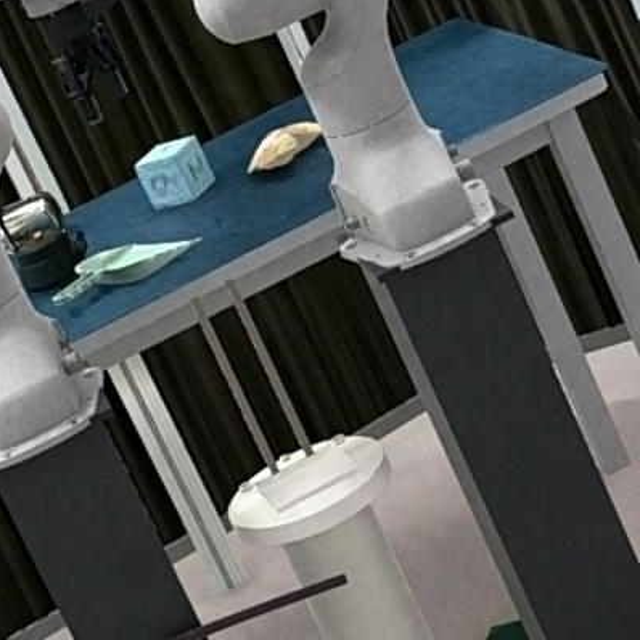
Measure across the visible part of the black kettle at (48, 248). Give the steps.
Real size ≈ 12.8 cm
Edge pixels: (29, 196), (63, 286)
Size in pixels = √((63 − 29)² + (286 − 196)²) = 96 px
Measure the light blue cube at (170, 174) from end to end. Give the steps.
Real size ≈ 9.3 cm
Edge pixels: (144, 187), (205, 159)
Size in pixels = √((205 − 144)² + (187 − 159)²) = 67 px
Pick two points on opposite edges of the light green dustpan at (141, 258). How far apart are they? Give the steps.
Real size ≈ 17.1 cm
Edge pixels: (77, 279), (202, 239)
Size in pixels = √((202 − 77)² + (279 − 239)²) = 131 px
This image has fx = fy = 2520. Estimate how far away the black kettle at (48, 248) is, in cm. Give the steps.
Distance = focal length × real size ÷ size in pixels = 2520 × 12.8 ÷ 96 = 336.0 cm
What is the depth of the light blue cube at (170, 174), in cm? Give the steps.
Distance = focal length × real size ÷ size in pixels = 2520 × 9.3 ÷ 67 = 349.8 cm
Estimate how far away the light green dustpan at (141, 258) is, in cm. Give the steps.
Distance = focal length × real size ÷ size in pixels = 2520 × 17.1 ÷ 131 = 328.9 cm
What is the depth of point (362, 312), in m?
4.10
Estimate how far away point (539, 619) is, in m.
2.99
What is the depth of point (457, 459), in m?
3.00
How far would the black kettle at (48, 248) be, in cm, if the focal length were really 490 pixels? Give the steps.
Distance = focal length × real size ÷ size in pixels = 490 × 12.8 ÷ 96 = 65.3 cm
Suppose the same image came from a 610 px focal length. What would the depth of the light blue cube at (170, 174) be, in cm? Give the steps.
Distance = focal length × real size ÷ size in pixels = 610 × 9.3 ÷ 67 = 84.7 cm
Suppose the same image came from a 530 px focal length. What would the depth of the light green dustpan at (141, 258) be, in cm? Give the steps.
Distance = focal length × real size ÷ size in pixels = 530 × 17.1 ÷ 131 = 69.2 cm
